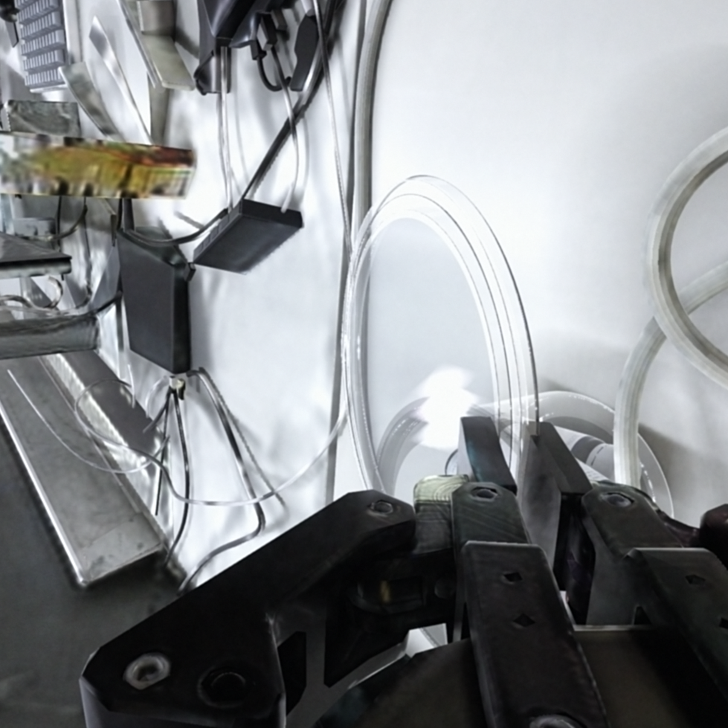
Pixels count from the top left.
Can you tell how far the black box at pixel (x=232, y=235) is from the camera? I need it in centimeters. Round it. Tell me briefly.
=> Along the camera's viewing axis, the black box at pixel (x=232, y=235) is 53cm out.
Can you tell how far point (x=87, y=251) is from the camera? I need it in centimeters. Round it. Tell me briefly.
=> Along the camera's viewing axis, point (x=87, y=251) is 101cm out.
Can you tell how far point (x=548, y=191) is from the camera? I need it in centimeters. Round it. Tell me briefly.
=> Along the camera's viewing axis, point (x=548, y=191) is 33cm out.
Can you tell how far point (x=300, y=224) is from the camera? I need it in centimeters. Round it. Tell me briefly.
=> Along the camera's viewing axis, point (x=300, y=224) is 52cm out.
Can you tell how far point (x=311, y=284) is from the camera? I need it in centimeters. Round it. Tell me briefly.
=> Along the camera's viewing axis, point (x=311, y=284) is 53cm out.
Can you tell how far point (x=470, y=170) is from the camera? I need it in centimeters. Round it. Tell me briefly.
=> Along the camera's viewing axis, point (x=470, y=170) is 37cm out.
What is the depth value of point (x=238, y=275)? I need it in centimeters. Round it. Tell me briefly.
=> From where the picture was taken, point (x=238, y=275) is about 63cm away.
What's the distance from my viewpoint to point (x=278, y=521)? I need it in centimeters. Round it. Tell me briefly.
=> Relative to the camera, point (x=278, y=521) sits at a depth of 64cm.
